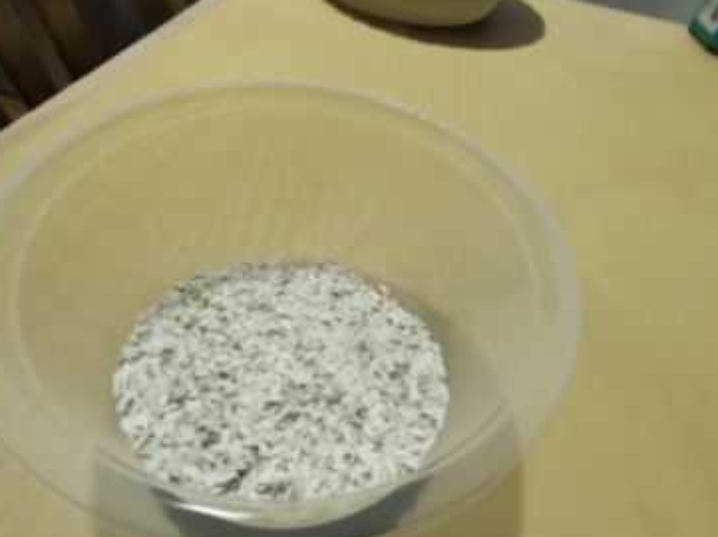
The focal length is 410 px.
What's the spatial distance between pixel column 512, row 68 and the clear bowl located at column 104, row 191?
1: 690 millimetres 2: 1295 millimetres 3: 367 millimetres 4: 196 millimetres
3

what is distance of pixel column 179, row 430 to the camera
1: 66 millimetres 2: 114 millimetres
2

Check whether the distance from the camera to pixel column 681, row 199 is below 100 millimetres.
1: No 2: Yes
1

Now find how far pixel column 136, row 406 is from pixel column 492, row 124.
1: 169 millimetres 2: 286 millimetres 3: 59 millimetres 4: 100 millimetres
2

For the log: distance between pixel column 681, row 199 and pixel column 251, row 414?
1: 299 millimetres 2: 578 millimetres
1

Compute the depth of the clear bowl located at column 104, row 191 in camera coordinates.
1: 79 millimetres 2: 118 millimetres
2

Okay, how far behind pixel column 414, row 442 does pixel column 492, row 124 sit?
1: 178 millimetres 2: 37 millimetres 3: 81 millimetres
1

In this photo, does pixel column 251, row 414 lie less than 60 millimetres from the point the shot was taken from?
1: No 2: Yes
1

